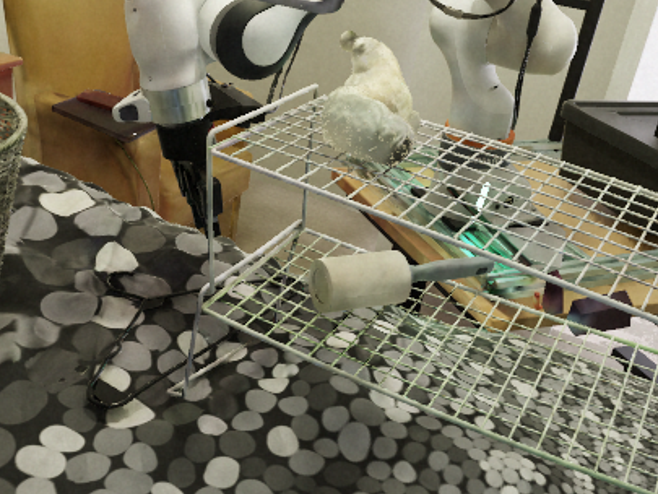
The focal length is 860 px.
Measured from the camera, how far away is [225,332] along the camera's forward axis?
3.934 feet

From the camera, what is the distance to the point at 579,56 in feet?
6.565

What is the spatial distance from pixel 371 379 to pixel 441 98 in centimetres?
176.0

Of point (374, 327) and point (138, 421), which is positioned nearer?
point (138, 421)

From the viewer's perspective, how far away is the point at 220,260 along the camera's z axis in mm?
1349

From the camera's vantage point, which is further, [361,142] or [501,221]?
[501,221]

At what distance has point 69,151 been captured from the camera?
2349 millimetres

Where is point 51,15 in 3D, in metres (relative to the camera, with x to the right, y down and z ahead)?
(-0.771, -0.643, 2.348)

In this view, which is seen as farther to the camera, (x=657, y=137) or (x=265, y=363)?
(x=657, y=137)

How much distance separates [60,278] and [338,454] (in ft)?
1.660

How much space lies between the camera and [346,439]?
103.9cm

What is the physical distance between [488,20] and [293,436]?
2.594 feet

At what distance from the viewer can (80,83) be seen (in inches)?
98.73

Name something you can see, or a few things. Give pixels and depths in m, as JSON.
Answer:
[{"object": "lint roller", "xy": [376, 288], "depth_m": 0.967}, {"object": "cream plush animal", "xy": [377, 121], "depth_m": 0.838}]

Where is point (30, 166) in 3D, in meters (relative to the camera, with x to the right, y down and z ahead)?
(-0.542, -0.146, 1.535)

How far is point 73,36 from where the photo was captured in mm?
2445

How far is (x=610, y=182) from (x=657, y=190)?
0.761 metres

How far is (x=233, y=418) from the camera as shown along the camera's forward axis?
41.26 inches
